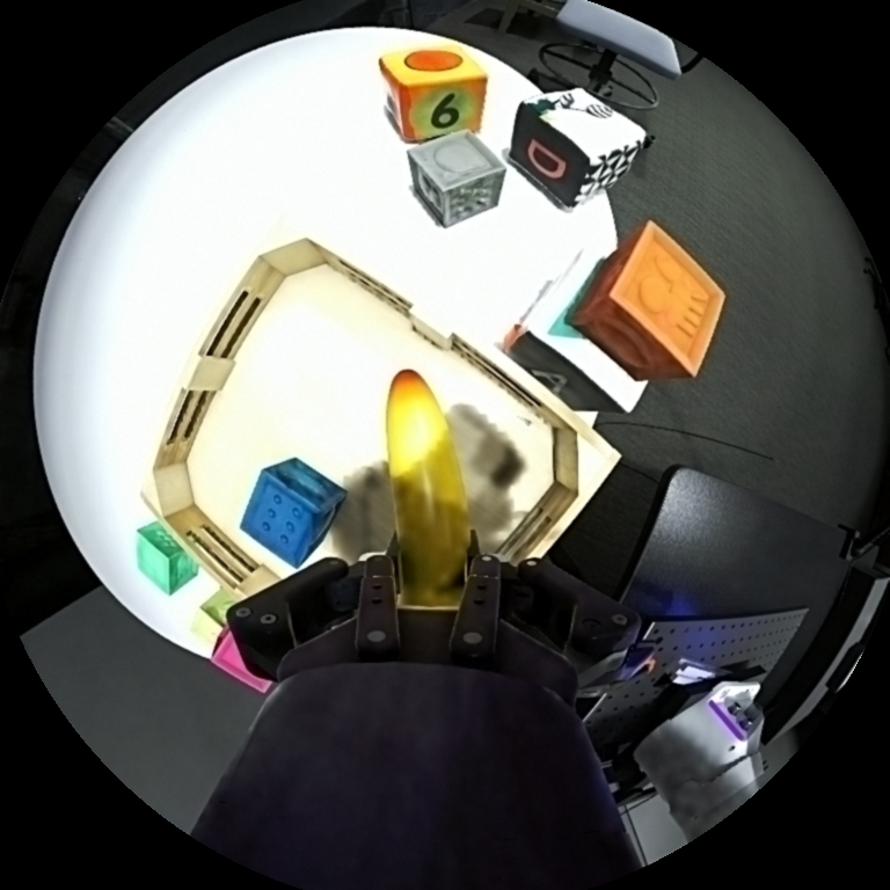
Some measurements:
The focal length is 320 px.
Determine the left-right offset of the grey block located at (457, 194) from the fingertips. right: 1.4 cm
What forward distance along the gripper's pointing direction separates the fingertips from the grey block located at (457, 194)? around 3.7 cm
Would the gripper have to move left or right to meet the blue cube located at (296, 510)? left
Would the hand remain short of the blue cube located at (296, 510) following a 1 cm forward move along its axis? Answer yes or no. yes
